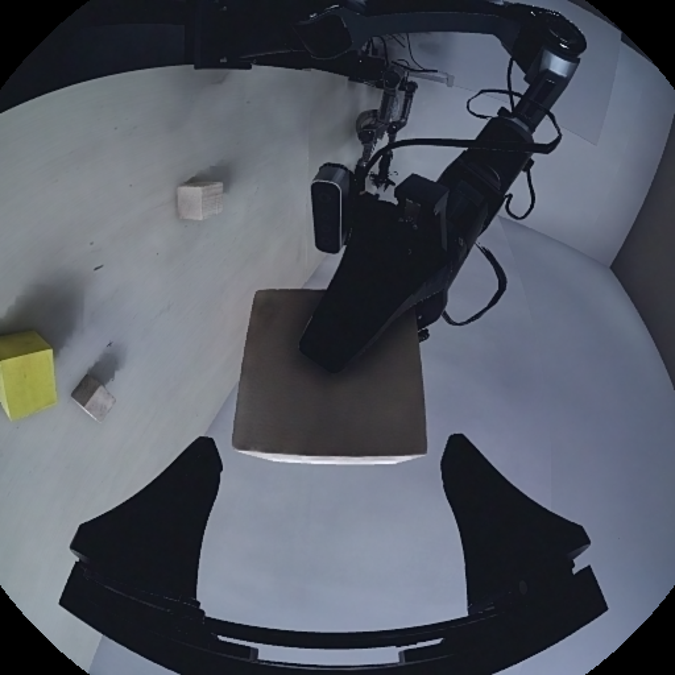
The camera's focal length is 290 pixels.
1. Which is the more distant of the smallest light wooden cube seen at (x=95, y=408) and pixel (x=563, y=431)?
It would be pixel (x=563, y=431).
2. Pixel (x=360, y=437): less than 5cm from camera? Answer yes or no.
no
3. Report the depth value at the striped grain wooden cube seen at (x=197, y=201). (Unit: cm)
About 33.7cm.
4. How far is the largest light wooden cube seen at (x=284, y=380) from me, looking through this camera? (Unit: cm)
Looks like 12.0cm.
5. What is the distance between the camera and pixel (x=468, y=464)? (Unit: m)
The camera is 0.089m from pixel (x=468, y=464).
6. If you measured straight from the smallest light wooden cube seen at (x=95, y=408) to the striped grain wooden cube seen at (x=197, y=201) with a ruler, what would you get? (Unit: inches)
The distance is about 11.9in.
